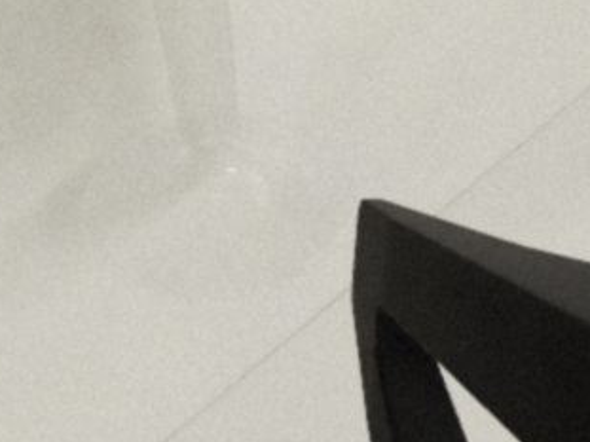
How far does the spot at pixel (401, 294) lie from the point of view of this shot in millimeters? 81 millimetres
How far are the spot at pixel (67, 116) and the clear wine glass at (249, 228) from each other in millimeters? 59 millimetres
Which has the lower depth value, the spot at pixel (494, 437) or the clear wine glass at (249, 228)? the clear wine glass at (249, 228)
